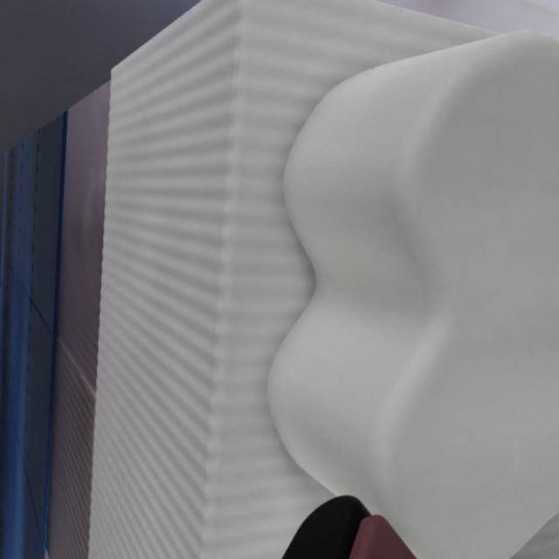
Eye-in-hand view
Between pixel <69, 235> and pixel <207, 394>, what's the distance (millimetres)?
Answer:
262
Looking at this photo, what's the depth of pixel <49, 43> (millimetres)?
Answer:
964
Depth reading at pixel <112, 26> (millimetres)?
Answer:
1001
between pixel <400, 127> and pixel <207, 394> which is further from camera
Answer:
pixel <207, 394>
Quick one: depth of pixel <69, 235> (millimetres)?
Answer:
397
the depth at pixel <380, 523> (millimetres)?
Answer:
109
